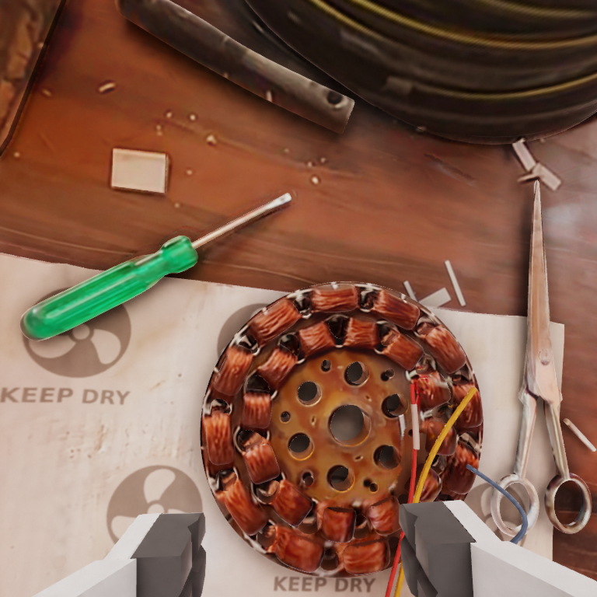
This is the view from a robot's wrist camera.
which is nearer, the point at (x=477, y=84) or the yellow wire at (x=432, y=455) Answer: yellow wire at (x=432, y=455)
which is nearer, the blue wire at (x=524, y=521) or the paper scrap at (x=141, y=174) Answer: blue wire
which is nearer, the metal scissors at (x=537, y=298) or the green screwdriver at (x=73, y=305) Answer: green screwdriver
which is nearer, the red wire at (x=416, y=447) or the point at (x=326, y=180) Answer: red wire at (x=416, y=447)
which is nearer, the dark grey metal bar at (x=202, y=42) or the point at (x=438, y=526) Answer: point at (x=438, y=526)
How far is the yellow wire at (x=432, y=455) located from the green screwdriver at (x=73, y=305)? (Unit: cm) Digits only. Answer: 16.9
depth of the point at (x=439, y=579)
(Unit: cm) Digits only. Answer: 6.2
